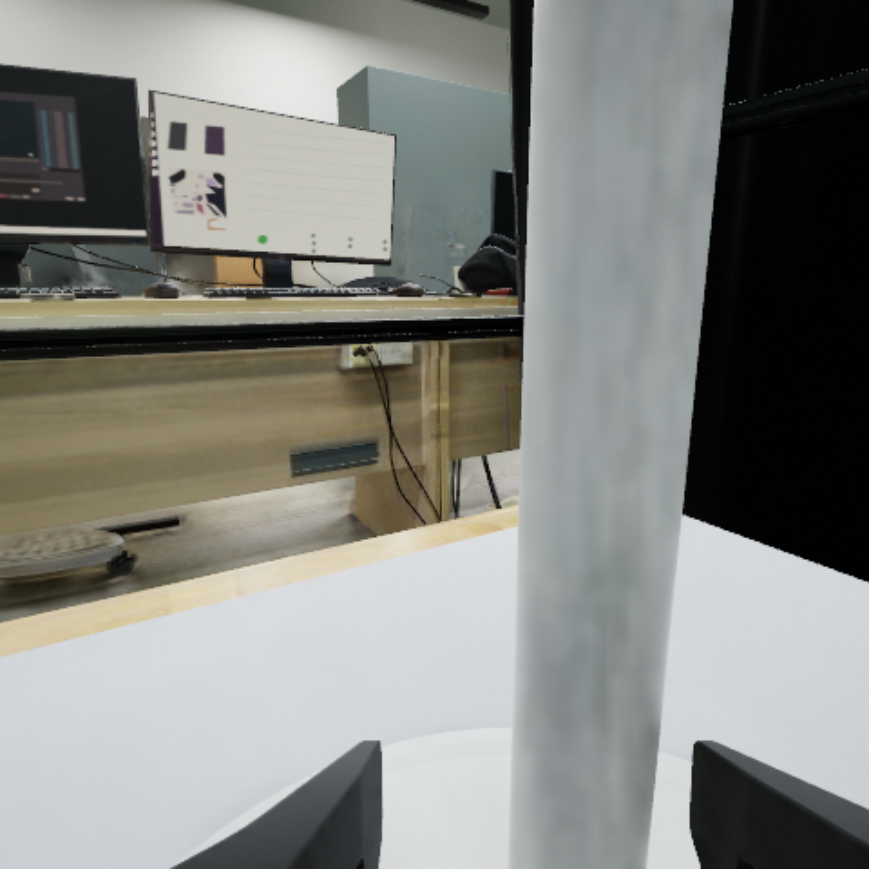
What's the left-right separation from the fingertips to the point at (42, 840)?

left: 5.2 in

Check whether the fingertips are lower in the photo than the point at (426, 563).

yep

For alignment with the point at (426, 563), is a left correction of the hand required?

yep

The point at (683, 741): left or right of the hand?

right

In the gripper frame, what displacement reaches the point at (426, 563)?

left: 1.3 in; down: 2.3 in; forward: 10.1 in

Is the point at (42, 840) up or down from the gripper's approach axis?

down

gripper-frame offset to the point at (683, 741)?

right: 2.6 in; down: 2.9 in; forward: 4.6 in

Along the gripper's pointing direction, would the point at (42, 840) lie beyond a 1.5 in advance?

yep

